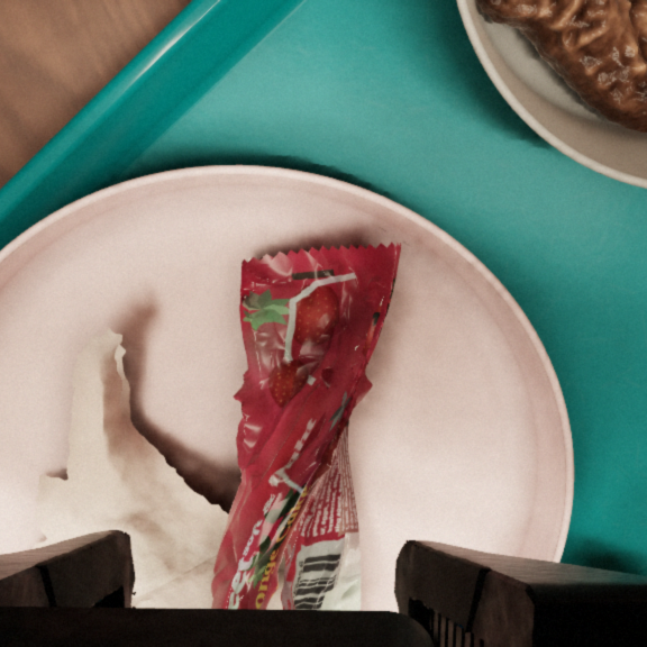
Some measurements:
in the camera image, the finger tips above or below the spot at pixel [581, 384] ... below
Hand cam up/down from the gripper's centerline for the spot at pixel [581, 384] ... up
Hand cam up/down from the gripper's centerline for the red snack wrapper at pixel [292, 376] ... up
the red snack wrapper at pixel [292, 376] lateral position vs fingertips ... right 0.7 centimetres
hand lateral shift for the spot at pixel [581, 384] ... right 9.2 centimetres
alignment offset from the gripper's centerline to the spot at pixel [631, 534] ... right 11.3 centimetres; down 3.4 centimetres
